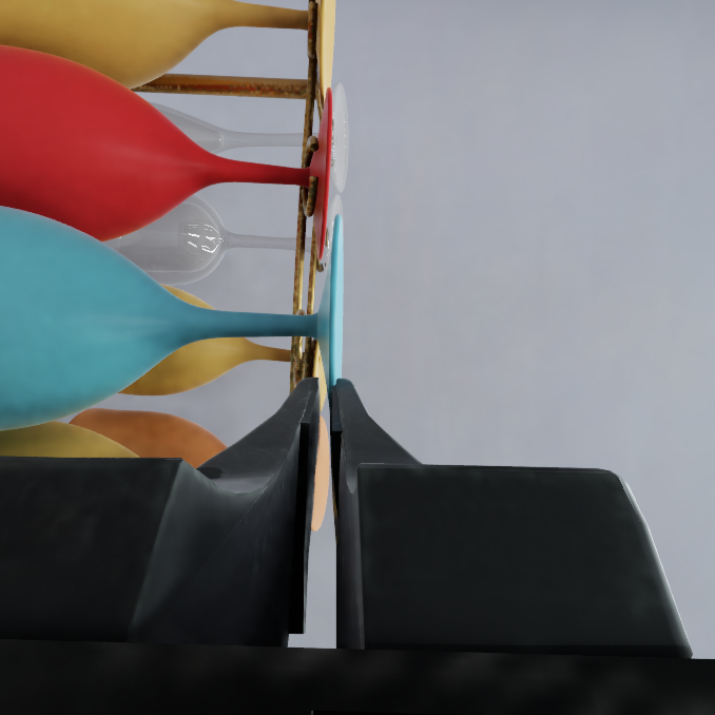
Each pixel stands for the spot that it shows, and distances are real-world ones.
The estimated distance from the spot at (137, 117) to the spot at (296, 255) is 0.087m.
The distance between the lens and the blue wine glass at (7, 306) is 0.136m.
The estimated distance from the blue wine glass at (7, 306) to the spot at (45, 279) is 0.013m.
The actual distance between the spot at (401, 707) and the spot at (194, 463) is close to 0.306m.
